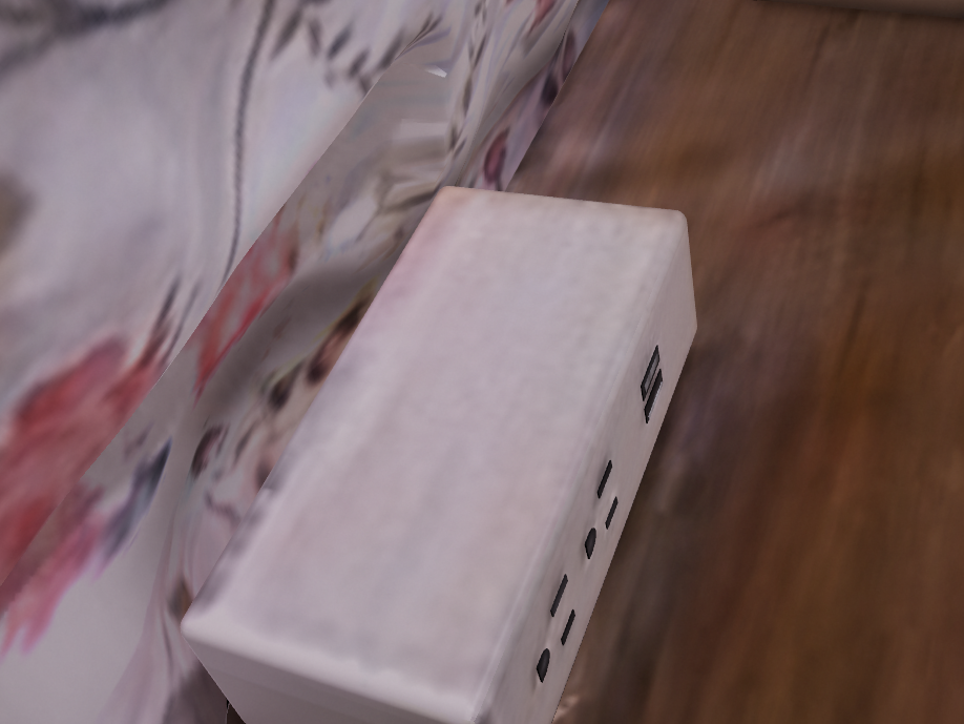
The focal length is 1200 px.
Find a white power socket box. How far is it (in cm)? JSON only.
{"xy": [409, 541], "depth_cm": 24.4}
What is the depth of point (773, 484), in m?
0.29
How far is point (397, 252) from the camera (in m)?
0.39
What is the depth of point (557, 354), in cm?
27.0
